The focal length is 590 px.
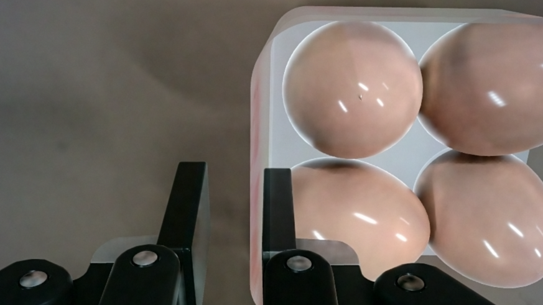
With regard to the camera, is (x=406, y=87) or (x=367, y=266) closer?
(x=406, y=87)

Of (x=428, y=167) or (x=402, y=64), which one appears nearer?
(x=402, y=64)

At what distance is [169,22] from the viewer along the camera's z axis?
0.19m

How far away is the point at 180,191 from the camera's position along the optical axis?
0.13 meters

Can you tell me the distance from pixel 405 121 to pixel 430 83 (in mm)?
19

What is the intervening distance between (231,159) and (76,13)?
0.07 metres

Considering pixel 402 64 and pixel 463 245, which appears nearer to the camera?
pixel 402 64

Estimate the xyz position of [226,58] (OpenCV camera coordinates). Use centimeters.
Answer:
(-1.5, -3.2, 19.7)

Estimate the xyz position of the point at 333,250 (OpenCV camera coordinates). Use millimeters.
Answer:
(12, 19, 115)

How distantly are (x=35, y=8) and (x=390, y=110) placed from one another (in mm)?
121

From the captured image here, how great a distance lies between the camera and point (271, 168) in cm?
14.3

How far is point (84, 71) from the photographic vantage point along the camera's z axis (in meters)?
0.20

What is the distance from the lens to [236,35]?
0.636 feet

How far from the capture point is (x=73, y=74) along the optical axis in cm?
19.9

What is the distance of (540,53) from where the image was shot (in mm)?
146

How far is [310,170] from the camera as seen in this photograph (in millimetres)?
178

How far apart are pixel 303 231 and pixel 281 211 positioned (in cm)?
4.9
